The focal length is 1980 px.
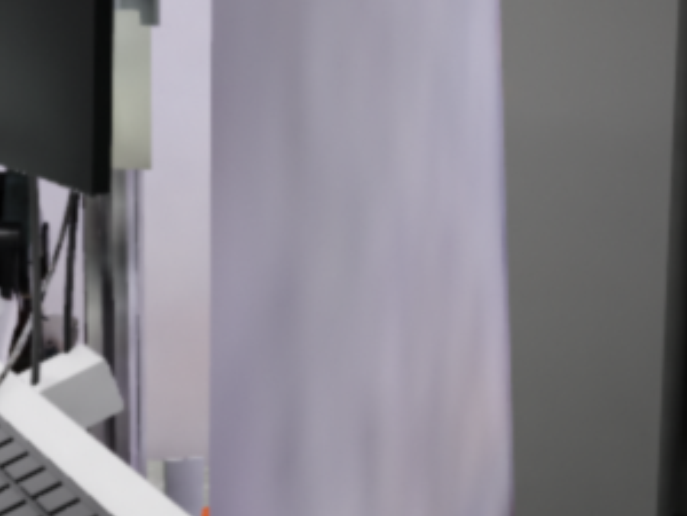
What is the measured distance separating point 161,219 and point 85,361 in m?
1.12

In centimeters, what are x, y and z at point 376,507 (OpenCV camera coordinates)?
(2.8, 21.3, 169.7)

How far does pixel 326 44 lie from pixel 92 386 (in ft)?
1.24

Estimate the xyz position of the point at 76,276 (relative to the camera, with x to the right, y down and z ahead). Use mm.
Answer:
(-324, 22, 2395)

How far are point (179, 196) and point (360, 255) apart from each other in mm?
754

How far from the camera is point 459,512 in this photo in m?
2.02

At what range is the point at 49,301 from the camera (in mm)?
2412

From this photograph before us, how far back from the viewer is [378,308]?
5.515ft

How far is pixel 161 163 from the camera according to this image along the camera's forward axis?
7.663 ft

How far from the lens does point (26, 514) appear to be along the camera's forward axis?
1.02 metres

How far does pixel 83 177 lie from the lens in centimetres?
103.7

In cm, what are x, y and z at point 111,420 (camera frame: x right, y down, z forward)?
(-15.1, 10.6, 128.1)

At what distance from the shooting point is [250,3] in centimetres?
128.9

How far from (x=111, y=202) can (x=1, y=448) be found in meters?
0.21

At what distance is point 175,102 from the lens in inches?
91.24

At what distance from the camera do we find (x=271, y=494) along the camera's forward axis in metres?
1.40

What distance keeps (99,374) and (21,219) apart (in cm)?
53.3

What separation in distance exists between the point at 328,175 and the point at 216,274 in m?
0.28
